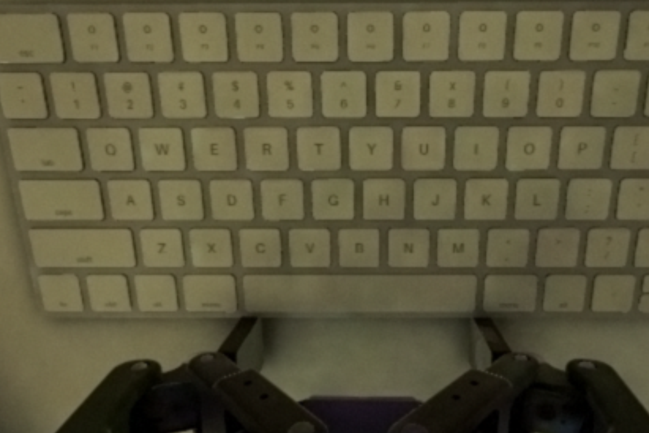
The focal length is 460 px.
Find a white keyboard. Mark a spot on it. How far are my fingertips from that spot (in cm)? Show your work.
Where the fingertips would meet: pixel (366, 326), depth ≈ 20.5 cm
White keyboard: pixel (390, 174), depth ≈ 17.1 cm
Forward = object depth − fingertip depth = 17.1 − 20.5 = -3.4 cm
Right of the fingertips ≈ 0.9 cm
Down from the fingertips ≈ -6.2 cm
Straight-line distance = √(forward² + right² + down²) = √((-3.4)² + 0.9² + (-6.2)²) = 7.1 cm
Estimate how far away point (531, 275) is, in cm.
18.0
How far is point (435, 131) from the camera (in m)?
0.17
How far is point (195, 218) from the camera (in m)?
0.17
